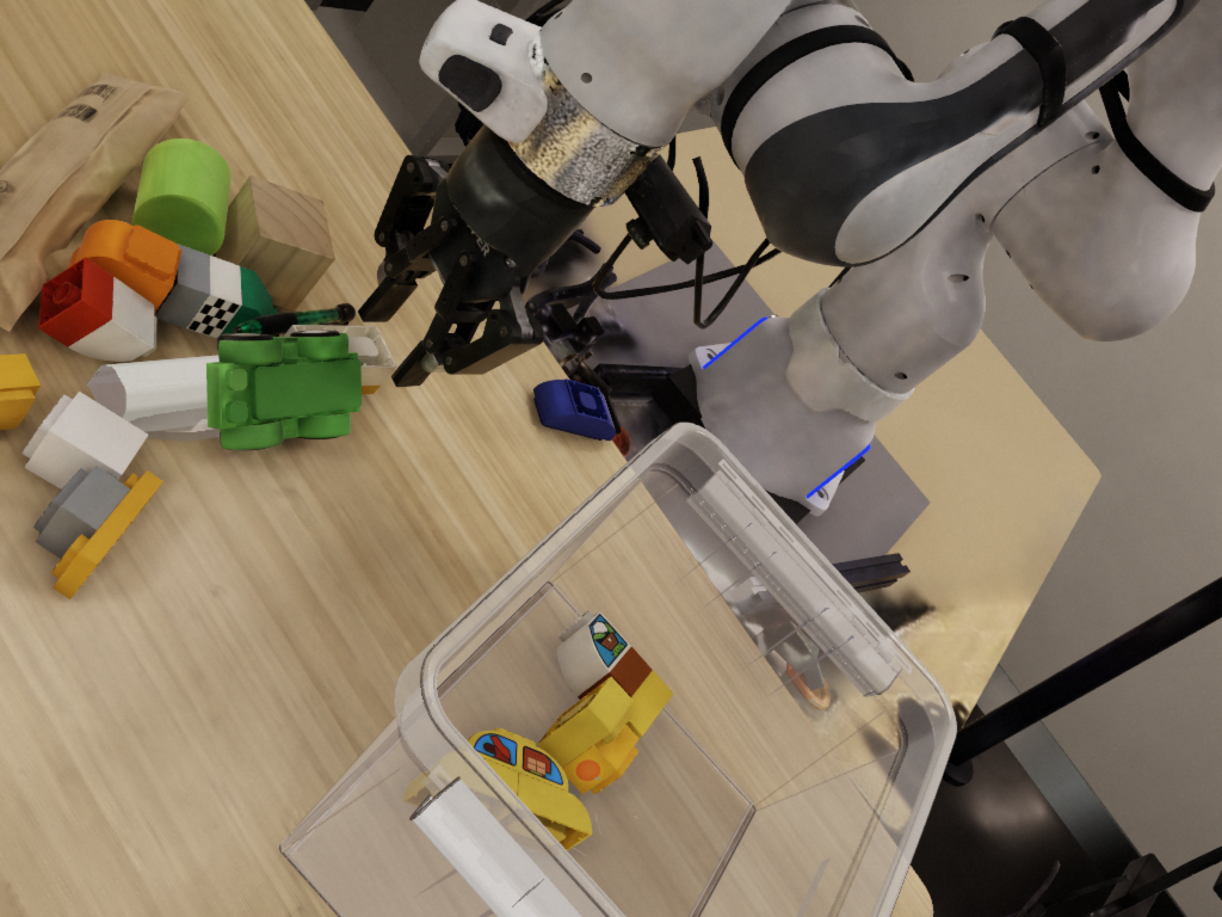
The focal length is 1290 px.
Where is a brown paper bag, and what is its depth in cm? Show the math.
Position in the image: (105, 141)
Edge pixels: (18, 150), (96, 212)
Size in the image = √((96 − 18)² + (212 − 150)²) = 100 px
Real size ≈ 5.4 cm
Depth = focal length × real size ÷ size in the image = 1290 × 5.4 ÷ 100 = 69.7 cm
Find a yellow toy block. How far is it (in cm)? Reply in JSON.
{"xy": [604, 750], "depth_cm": 71.3}
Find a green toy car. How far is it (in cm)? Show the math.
Position in the image: (320, 363)
Edge pixels: (282, 336), (286, 438)
Size in the image = √((286 − 282)² + (438 − 336)²) = 102 px
Real size ≈ 5.6 cm
Depth = focal length × real size ÷ size in the image = 1290 × 5.6 ÷ 102 = 70.8 cm
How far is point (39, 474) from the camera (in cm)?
62.3
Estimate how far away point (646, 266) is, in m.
1.360
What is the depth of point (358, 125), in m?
0.986
